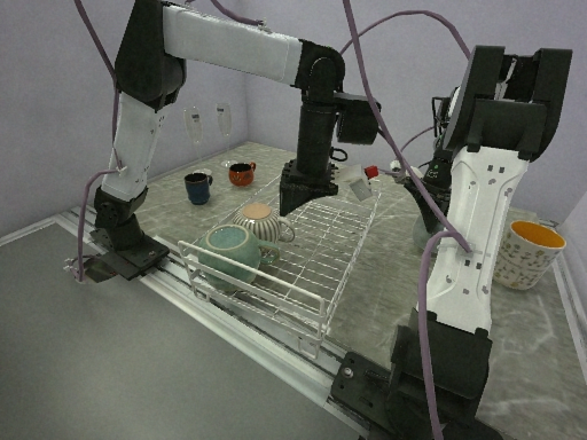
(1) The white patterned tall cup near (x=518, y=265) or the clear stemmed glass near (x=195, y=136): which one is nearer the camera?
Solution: The closer one is the white patterned tall cup.
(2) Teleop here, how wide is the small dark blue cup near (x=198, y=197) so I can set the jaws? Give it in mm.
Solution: Close to 64 mm.
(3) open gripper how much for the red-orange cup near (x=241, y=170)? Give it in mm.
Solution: Around 82 mm across.
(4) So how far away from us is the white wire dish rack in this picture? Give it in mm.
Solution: I'd say 416 mm.
